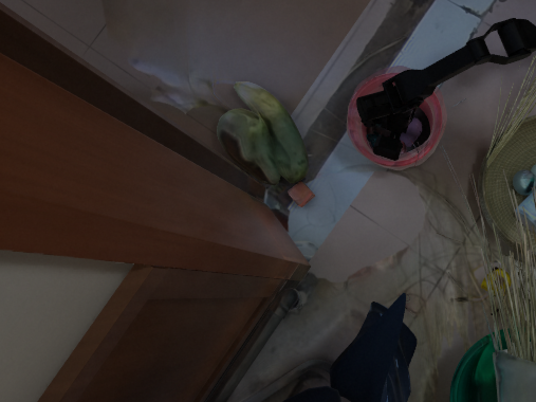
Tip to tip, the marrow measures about 0.18 m.
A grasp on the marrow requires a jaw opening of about 0.11 m.
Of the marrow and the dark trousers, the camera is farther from the marrow.
